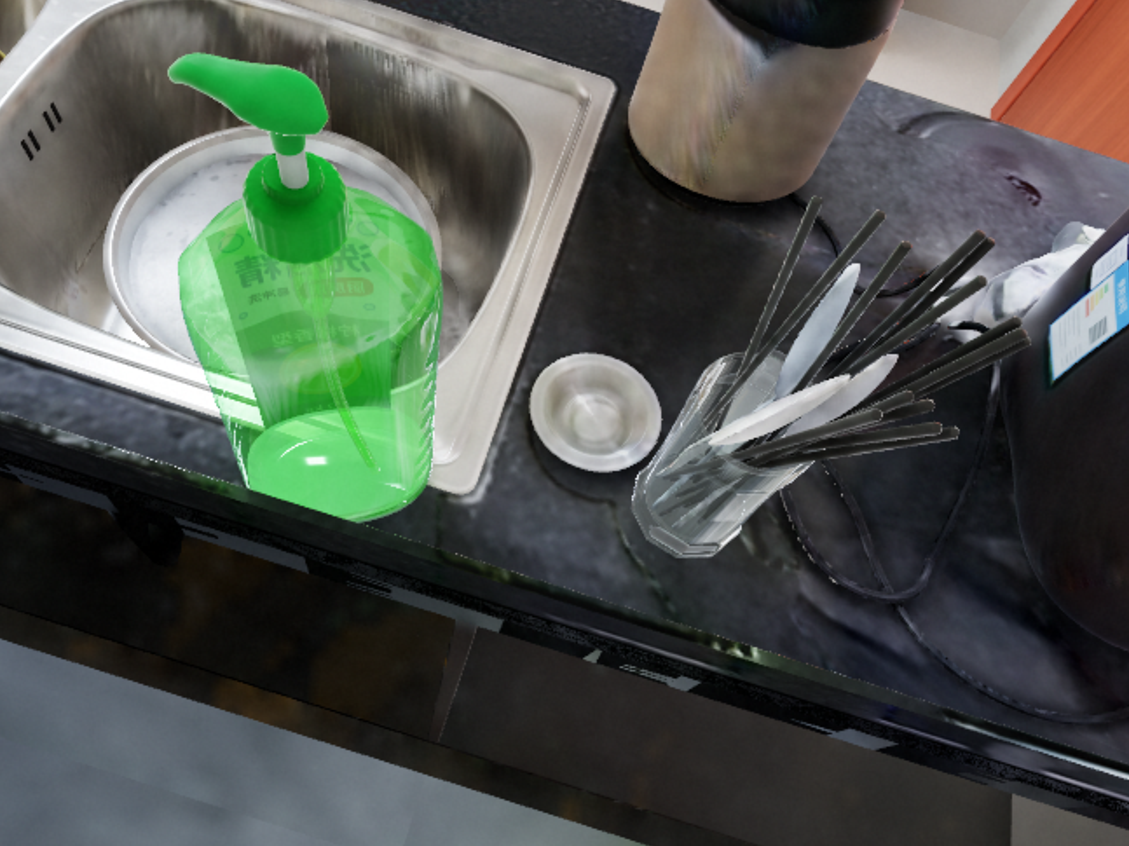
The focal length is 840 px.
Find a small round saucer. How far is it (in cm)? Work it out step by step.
Location: (587, 429)
Endpoints: (530, 412), (661, 412)
Apparent size = 661 - 530 = 131 px
True size ~ 8.7 cm
Distance from the camera = focal length * true size / apparent size = 840 * 8.7 / 131 = 55.8 cm
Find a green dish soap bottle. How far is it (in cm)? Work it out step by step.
Location: (353, 368)
Endpoints: (204, 372), (439, 345)
Apparent size = sqrt((439 - 204)**2 + (372 - 345)**2) = 237 px
True size ~ 9.8 cm
Distance from the camera = focal length * true size / apparent size = 840 * 9.8 / 237 = 34.7 cm
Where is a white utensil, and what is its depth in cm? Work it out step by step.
Location: (772, 421)
Endpoints: (712, 444), (847, 381)
Apparent size = sqrt((847 - 712)**2 + (444 - 381)**2) = 149 px
True size ~ 6.1 cm
Distance from the camera = focal length * true size / apparent size = 840 * 6.1 / 149 = 34.4 cm
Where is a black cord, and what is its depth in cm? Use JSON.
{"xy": [1082, 719], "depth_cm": 51.3}
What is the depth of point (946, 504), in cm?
57.3
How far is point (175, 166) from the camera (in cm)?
72.0
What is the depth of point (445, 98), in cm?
71.3
